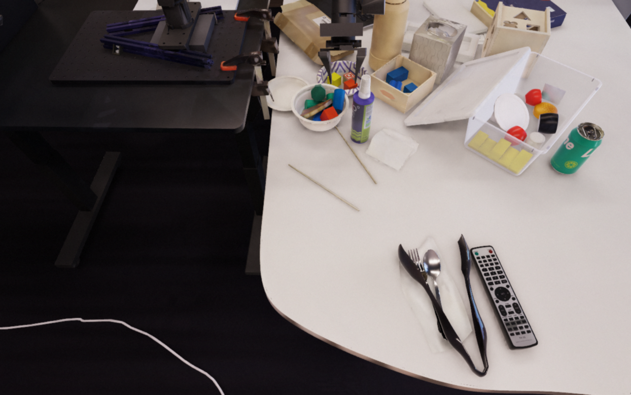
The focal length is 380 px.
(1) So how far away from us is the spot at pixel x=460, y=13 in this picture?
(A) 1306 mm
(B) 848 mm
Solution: (A)
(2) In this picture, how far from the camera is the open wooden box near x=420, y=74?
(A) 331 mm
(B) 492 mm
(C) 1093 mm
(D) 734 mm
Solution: (C)
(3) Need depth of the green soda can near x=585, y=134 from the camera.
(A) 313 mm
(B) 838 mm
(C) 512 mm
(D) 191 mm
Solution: (B)
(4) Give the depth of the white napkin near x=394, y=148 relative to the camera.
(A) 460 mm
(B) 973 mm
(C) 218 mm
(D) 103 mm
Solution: (B)
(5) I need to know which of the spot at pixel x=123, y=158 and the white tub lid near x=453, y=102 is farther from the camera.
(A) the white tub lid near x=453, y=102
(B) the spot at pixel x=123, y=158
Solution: (B)
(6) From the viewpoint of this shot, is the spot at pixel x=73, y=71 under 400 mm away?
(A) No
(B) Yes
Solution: (A)
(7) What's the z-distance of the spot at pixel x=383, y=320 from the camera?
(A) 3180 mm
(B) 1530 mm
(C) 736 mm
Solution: (C)
